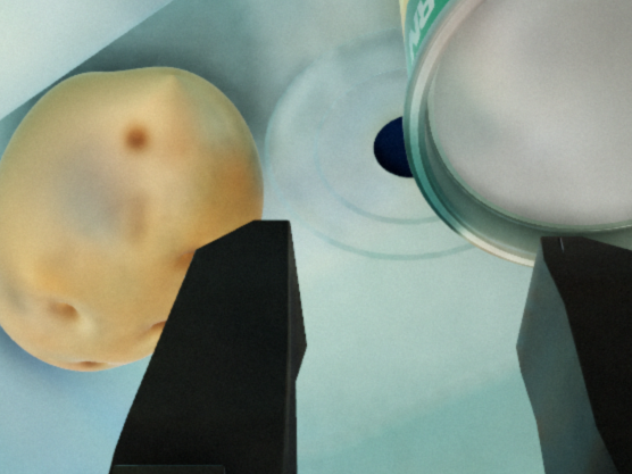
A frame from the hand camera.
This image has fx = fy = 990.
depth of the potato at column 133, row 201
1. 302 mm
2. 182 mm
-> 2.
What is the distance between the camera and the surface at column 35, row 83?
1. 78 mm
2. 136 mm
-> 2.
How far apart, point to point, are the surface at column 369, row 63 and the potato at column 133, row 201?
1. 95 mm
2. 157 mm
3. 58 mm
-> 3.
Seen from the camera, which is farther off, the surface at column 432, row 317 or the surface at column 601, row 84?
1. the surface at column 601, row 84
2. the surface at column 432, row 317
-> 2.
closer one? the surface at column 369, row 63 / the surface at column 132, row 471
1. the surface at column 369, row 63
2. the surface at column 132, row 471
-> 2.
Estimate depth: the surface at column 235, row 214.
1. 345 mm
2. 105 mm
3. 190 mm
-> 3.
